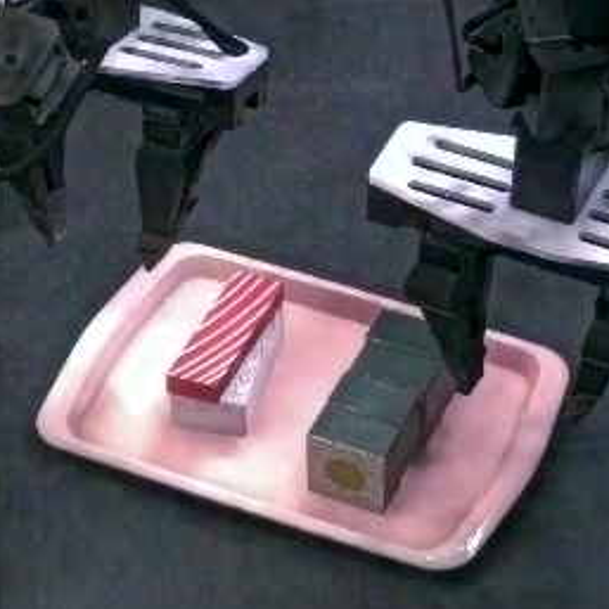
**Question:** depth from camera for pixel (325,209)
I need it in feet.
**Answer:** 5 feet

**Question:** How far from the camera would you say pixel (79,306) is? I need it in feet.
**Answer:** 4 feet

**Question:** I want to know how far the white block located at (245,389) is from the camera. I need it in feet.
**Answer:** 4 feet

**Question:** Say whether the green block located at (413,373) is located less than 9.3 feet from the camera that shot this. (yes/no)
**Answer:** yes

